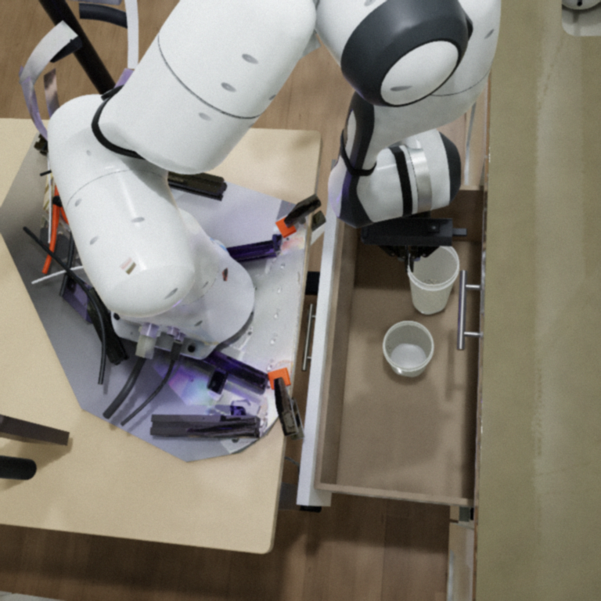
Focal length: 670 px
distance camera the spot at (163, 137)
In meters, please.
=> 0.57
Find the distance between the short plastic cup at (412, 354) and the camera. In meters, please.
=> 1.32
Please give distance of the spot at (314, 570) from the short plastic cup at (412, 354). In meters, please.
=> 0.67
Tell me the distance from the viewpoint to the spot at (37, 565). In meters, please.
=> 1.76
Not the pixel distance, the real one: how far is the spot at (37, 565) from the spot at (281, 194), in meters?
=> 1.28
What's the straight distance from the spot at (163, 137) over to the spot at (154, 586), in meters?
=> 1.44
